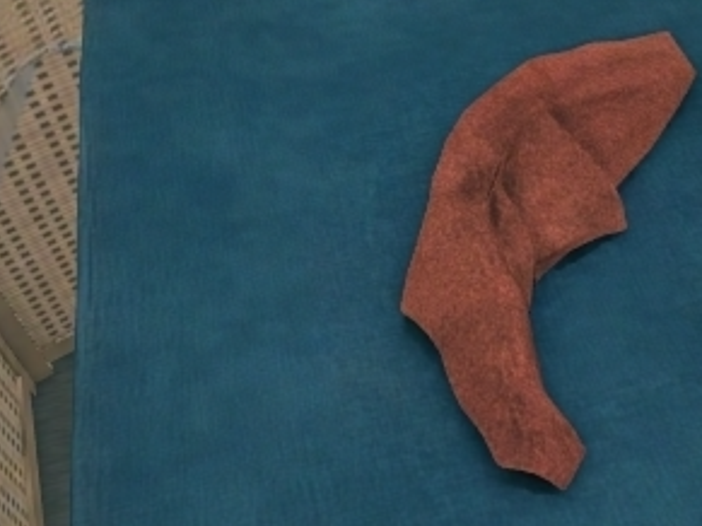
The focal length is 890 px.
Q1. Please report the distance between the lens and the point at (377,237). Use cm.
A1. About 53.8 cm

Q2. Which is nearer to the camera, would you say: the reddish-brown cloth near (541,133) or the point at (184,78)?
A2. The reddish-brown cloth near (541,133)

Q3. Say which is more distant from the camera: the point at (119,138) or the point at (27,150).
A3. The point at (27,150)

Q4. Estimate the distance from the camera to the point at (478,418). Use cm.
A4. About 43.3 cm

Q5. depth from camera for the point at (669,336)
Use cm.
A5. About 46.7 cm

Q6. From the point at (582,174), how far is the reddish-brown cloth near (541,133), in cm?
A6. About 3.9 cm

